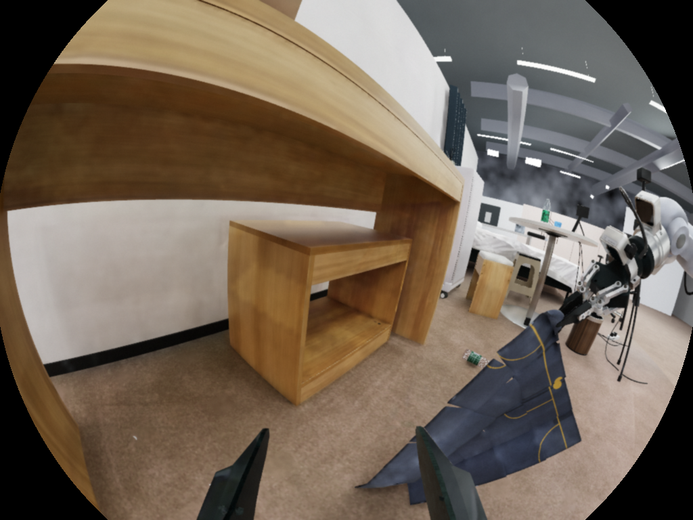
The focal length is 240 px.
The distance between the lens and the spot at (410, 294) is 109.9 cm.
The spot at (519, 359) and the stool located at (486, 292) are 142.0 cm apart.
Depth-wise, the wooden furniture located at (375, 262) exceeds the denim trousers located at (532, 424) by 49.9 cm.
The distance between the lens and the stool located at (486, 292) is 147.6 cm.
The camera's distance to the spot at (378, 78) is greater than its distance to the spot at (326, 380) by 55.7 cm.
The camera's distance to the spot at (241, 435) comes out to 47.5 cm.
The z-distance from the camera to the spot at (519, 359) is 25.9 cm.
